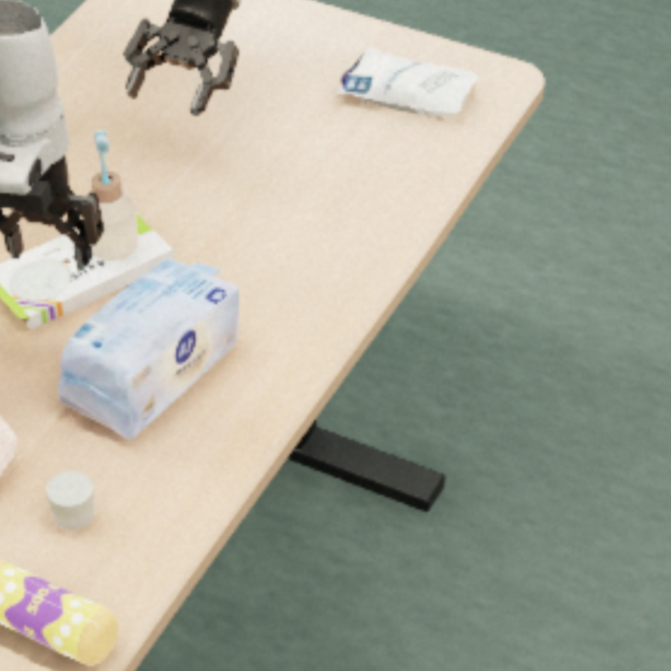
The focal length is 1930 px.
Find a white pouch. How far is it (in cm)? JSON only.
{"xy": [370, 83], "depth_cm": 270.0}
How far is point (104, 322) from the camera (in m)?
2.281
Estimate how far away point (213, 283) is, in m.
2.325
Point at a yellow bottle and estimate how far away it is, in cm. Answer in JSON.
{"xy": [90, 638], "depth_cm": 201.8}
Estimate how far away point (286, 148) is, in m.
2.658
